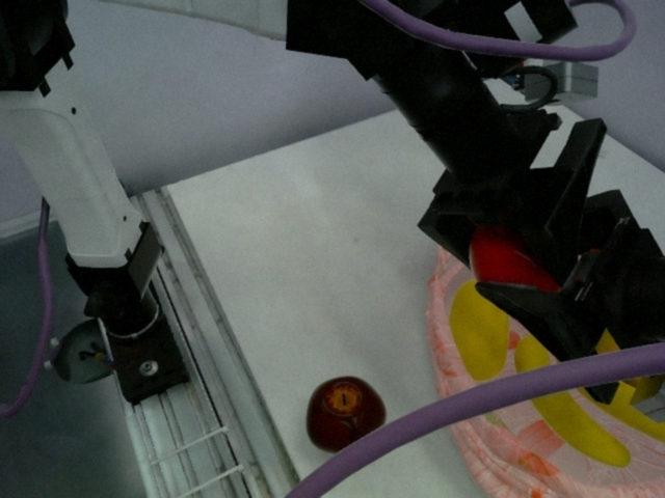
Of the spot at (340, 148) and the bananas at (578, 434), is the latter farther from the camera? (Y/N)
N
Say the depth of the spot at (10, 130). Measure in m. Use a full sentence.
The spot at (10, 130) has a depth from the camera of 0.409 metres.
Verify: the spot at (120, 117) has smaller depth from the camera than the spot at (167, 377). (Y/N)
N
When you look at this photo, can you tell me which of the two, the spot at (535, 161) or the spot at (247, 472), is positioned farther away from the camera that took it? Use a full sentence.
Comparing the spot at (535, 161) with the spot at (247, 472), the object at greater depth is the spot at (535, 161).
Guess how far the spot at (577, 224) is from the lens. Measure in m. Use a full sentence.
The camera sees the spot at (577, 224) at a depth of 0.389 metres.
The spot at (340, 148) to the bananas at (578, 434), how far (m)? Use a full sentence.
In the real scene, the spot at (340, 148) and the bananas at (578, 434) are separated by 0.566 metres, point to point.
